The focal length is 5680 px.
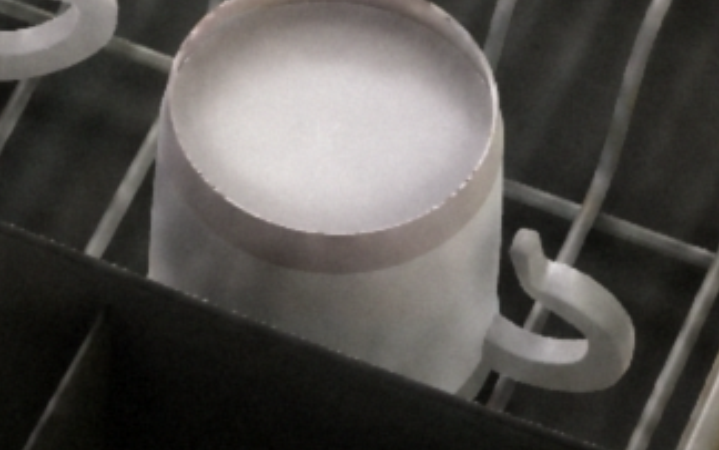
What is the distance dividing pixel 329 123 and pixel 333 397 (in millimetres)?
77

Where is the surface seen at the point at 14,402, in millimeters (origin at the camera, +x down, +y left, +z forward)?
(34, 67, 1100)

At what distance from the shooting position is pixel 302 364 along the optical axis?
1.05 m

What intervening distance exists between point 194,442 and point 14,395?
1.51 inches

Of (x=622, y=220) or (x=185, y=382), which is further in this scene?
(x=622, y=220)

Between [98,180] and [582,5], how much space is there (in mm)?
117

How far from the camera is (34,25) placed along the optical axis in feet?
4.05

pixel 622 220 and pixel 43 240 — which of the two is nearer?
pixel 43 240

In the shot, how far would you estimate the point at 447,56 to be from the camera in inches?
44.31

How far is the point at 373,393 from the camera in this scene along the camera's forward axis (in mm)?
1053

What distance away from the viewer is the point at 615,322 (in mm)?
1131

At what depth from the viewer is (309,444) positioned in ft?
3.52

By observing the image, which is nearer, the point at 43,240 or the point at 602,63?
the point at 43,240

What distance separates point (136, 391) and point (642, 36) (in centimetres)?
15.9

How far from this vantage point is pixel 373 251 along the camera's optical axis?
1092 mm

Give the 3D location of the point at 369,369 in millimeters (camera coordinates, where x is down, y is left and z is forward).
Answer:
(27, -2, 1049)

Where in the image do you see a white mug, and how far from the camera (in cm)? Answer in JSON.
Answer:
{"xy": [376, 180], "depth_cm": 110.8}

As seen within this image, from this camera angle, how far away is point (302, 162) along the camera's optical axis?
3.639 feet
